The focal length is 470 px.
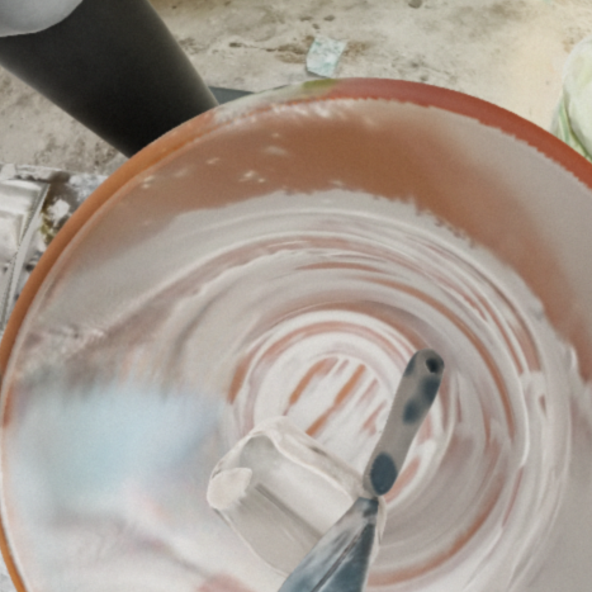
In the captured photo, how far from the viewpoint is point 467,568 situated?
0.227 meters

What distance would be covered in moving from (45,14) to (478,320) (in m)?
0.289

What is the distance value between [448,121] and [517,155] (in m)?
0.024

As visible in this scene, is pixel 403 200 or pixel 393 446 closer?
pixel 403 200

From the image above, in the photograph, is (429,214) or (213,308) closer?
(429,214)

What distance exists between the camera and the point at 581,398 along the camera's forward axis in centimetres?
17.6

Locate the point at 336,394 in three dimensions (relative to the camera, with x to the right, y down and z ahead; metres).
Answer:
(0.028, 0.067, 0.316)

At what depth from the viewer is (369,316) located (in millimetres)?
314

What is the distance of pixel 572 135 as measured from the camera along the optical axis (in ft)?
2.968

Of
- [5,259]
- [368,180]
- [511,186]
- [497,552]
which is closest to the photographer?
[511,186]

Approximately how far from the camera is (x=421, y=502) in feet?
0.960

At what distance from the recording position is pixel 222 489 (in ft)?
0.816

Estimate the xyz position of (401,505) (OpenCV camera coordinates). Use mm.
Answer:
(74, 141, 295)

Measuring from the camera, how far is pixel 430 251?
8.53 inches

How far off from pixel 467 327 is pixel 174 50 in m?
0.357

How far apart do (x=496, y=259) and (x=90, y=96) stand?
342mm

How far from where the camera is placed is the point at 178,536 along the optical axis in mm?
239

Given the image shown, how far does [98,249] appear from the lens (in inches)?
6.59

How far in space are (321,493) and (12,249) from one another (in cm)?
31.0

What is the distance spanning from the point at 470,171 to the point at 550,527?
6.59 inches

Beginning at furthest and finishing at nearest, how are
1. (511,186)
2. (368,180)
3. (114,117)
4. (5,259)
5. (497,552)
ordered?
(114,117) → (5,259) → (497,552) → (368,180) → (511,186)

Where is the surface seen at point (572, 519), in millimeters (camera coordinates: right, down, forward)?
(129, 96, 173)

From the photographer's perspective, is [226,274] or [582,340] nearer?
[582,340]
